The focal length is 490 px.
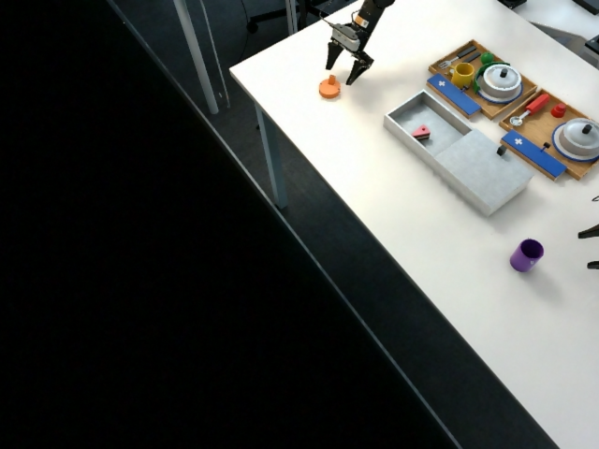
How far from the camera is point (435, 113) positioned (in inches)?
51.00

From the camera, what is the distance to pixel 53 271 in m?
1.79

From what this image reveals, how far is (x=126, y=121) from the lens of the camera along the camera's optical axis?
7.779 feet

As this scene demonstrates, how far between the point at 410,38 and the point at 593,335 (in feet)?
3.06

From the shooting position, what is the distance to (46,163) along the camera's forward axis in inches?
89.70

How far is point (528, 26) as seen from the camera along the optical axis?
1.44m

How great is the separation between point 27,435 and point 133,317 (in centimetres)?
103.7

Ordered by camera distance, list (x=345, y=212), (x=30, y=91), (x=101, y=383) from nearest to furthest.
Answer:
1. (x=101, y=383)
2. (x=345, y=212)
3. (x=30, y=91)

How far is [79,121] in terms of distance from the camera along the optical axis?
2.39 meters

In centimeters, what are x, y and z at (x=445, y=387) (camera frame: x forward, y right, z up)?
(168.4, 49.8, -55.9)

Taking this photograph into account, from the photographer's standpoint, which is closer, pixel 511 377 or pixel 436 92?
pixel 511 377

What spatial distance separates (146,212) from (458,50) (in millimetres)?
1393

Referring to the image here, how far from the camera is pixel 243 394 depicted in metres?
1.72

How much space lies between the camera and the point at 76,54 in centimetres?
262.7

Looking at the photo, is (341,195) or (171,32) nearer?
(341,195)

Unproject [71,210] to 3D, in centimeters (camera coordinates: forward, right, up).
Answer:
(214.1, -100.3, 6.4)

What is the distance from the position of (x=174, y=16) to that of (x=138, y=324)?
1.77 metres
